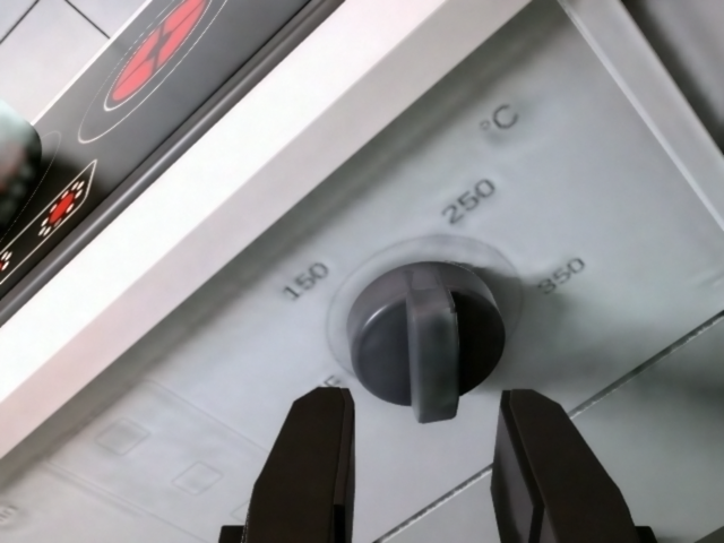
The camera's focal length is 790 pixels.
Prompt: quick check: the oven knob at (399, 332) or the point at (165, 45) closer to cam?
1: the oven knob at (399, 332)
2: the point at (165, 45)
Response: 1

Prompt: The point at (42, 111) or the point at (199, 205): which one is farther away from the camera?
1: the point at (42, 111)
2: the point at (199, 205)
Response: 1

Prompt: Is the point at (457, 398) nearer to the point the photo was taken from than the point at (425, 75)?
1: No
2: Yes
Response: 1

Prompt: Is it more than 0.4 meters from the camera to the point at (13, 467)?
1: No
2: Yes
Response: 1

